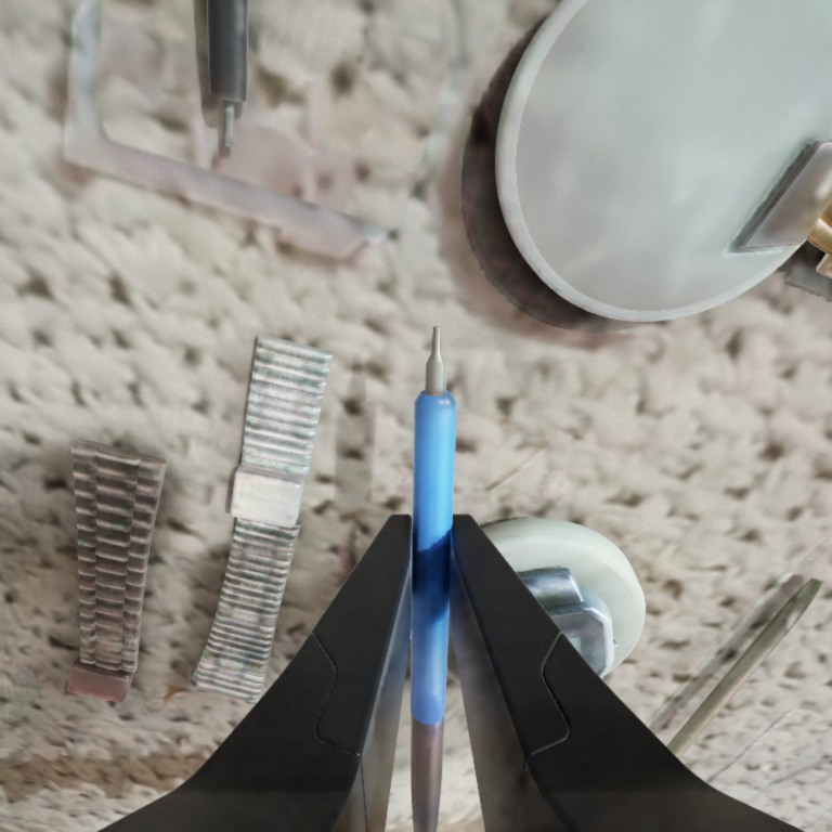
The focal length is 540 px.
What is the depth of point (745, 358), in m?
0.111
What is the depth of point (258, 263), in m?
0.104
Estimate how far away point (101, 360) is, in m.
0.114
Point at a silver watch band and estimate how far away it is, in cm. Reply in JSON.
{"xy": [301, 369], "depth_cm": 11.0}
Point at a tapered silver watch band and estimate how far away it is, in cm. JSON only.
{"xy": [106, 508], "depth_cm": 12.7}
